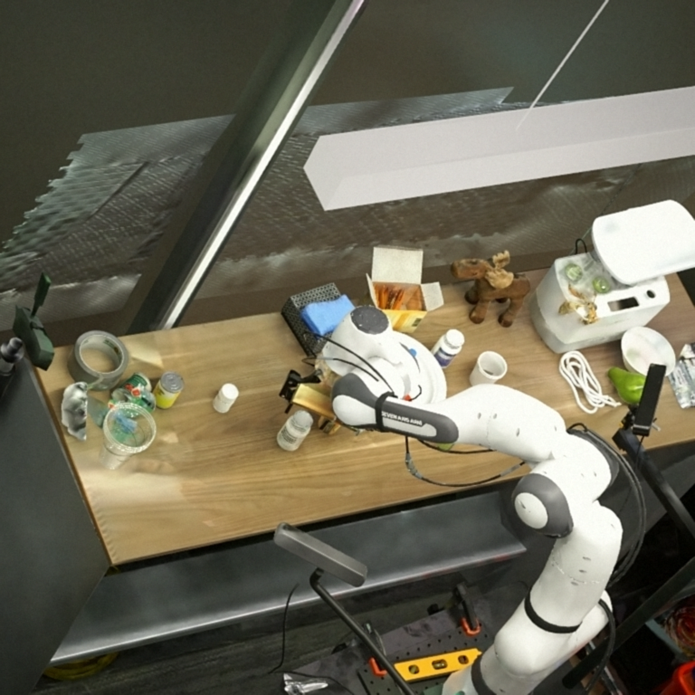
Input: how far away is the white bottle seen at (284, 438) from the camera in this shot
Use a full sentence.
Output: The distance between the camera and the white bottle seen at (284, 438) comes out to 452 cm.
Input: What's the range from the camera to the yellow can seen at (164, 401)? Use a full sentence.
Output: Seen from the camera, the yellow can seen at (164, 401) lies at a depth of 446 cm.
Input: Find the distance between the grey tape roll seen at (77, 365) and the camera. Use a full sentence.
Output: From where the picture was taken, the grey tape roll seen at (77, 365) is about 442 cm away.
Input: Report the depth value at the white container seen at (640, 259). Use a full sentence.
Output: Relative to the camera, the white container seen at (640, 259) sits at a depth of 472 cm.
Input: What depth does the camera see the brown plush moose seen at (507, 288) at? Use a full sentence.
Output: In this image, the depth of the brown plush moose seen at (507, 288) is roughly 482 cm.
